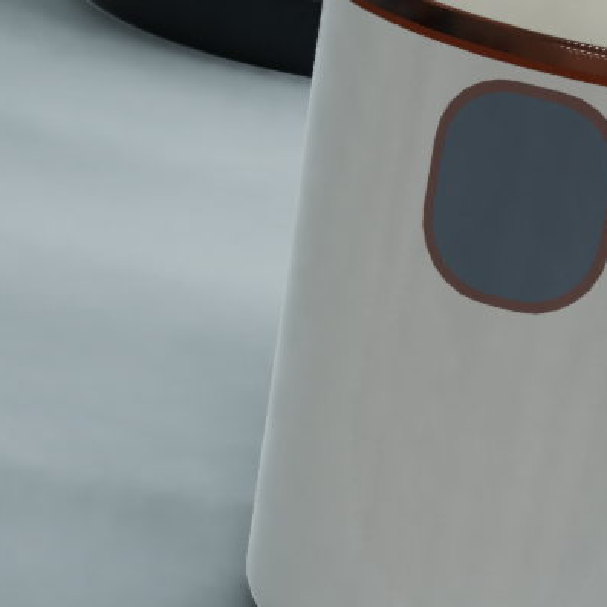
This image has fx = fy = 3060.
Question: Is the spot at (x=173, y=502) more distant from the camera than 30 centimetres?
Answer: Yep.

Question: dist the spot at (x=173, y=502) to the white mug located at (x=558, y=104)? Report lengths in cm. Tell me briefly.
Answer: roughly 11.6 centimetres

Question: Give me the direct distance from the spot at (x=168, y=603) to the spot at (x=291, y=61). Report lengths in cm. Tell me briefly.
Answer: About 31.4 centimetres.

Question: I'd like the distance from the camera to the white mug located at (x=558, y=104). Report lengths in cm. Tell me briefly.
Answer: About 37.0 centimetres.

